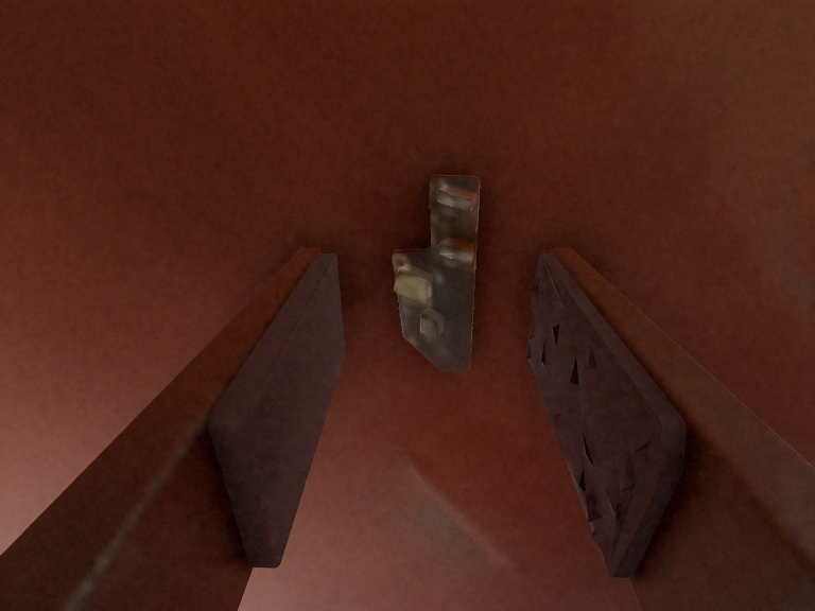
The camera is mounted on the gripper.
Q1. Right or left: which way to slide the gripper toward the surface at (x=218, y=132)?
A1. left

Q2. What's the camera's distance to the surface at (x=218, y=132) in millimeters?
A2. 75 mm

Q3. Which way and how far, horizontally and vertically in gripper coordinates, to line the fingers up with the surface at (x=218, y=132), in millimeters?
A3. left 39 mm, up 29 mm

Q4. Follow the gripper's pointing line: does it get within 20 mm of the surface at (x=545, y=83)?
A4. no

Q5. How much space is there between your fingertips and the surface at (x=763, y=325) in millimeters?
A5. 70 mm

